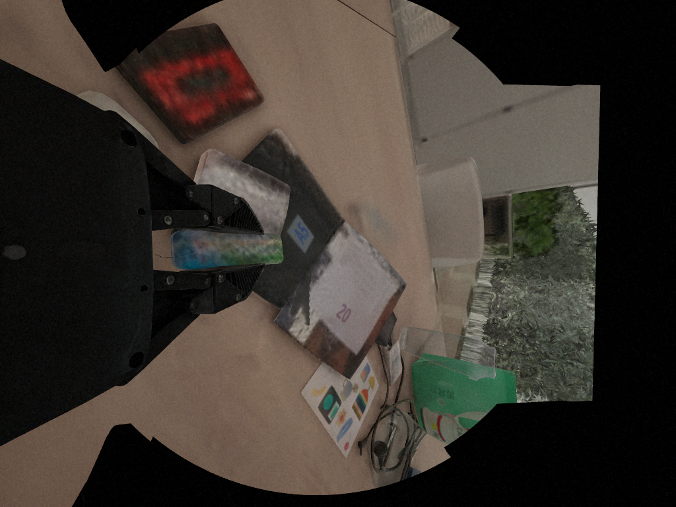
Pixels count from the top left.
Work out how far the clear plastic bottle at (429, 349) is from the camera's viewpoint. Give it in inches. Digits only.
20.9
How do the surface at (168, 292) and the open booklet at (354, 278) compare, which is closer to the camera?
surface at (168, 292)
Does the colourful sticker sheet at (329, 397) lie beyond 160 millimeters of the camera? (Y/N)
Y
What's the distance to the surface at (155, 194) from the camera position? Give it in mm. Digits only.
96
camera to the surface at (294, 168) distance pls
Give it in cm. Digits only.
30.2
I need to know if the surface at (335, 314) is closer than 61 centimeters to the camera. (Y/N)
Y
